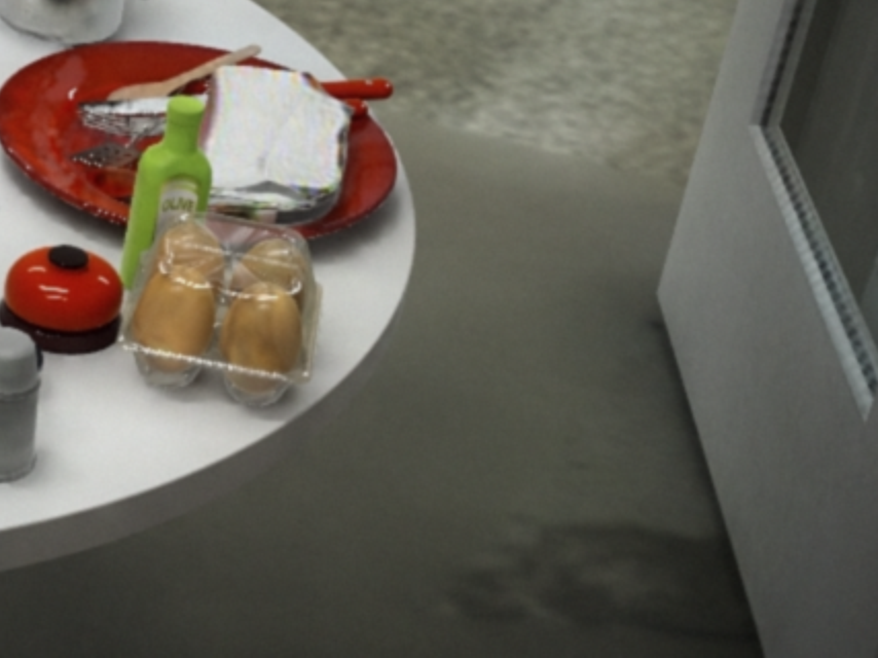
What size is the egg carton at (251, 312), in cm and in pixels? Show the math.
Physical span ≈ 10.6 cm
Edges: (129, 288), (320, 326)
Span in the image = √((320 - 129)² + (326 - 288)²) = 195 px
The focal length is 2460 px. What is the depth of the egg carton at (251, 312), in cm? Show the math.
Depth = focal length × physical span / span in the image = 2460 × 10.6 / 195 = 133.7 cm
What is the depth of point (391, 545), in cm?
247.4
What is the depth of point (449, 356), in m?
2.807
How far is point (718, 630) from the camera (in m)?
2.422
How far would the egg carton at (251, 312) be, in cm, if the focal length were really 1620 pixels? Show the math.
Depth = focal length × physical span / span in the image = 1620 × 10.6 / 195 = 88.1 cm
